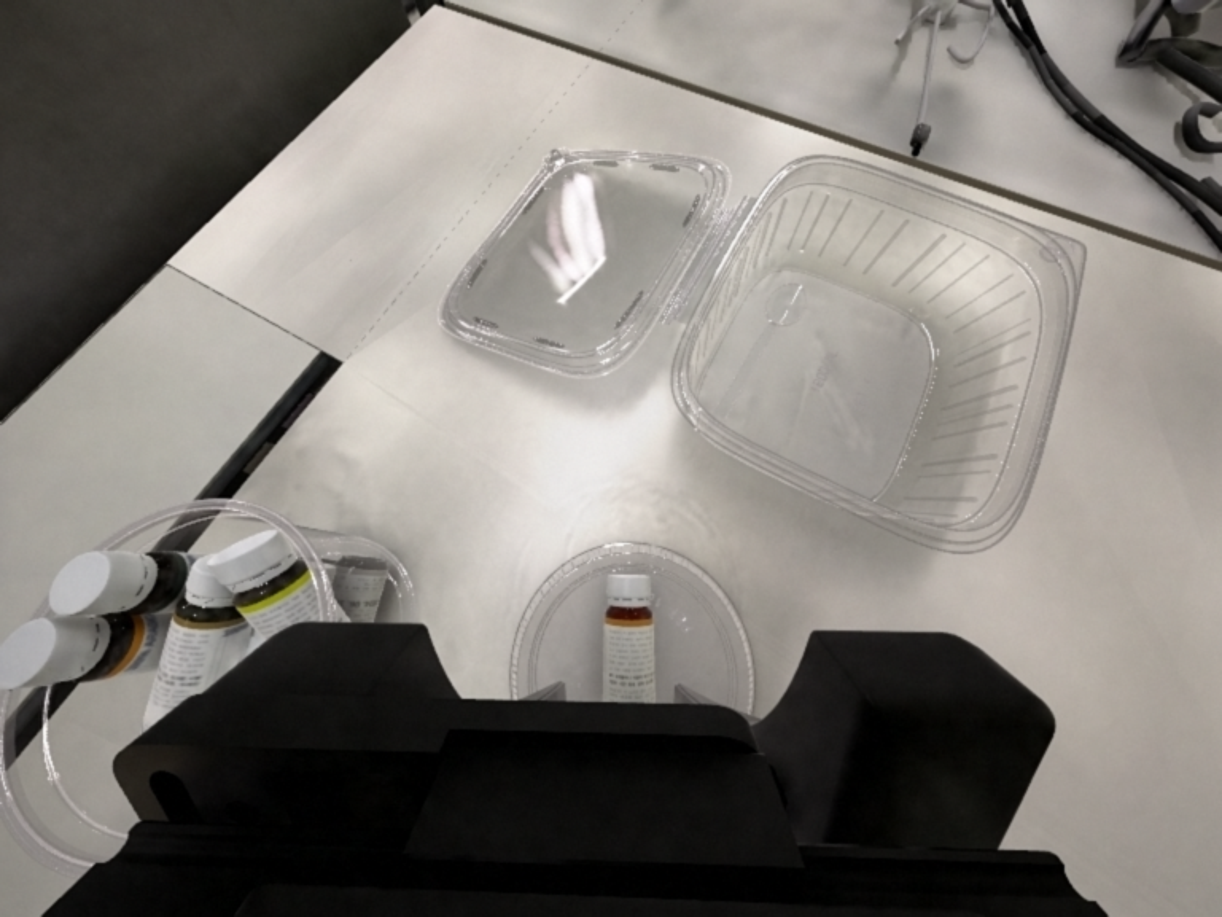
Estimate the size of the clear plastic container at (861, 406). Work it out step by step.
True size: about 32.6 cm
Edges: (509, 207), (1053, 412)
Apparent size = sqrt((1053 - 509)^2 + (412 - 207)^2) = 581 px
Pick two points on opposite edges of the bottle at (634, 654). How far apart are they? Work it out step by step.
True size: about 2.3 cm
Edges: (603, 654), (653, 654)
Apparent size = 653 - 603 = 50 px
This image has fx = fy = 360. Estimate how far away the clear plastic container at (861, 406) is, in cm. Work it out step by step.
Depth = focal length * true size / apparent size = 360 * 32.6 / 581 = 20.2 cm
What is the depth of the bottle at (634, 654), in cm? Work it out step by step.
Depth = focal length * true size / apparent size = 360 * 2.3 / 50 = 16.6 cm
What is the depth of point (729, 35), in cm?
30.9
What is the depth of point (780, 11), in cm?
31.6
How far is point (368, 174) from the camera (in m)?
0.279
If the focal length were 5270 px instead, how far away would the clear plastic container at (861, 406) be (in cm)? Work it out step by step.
Depth = focal length * true size / apparent size = 5270 * 32.6 / 581 = 295.7 cm
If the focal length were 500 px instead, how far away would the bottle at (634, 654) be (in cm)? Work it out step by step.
Depth = focal length * true size / apparent size = 500 * 2.3 / 50 = 23.0 cm
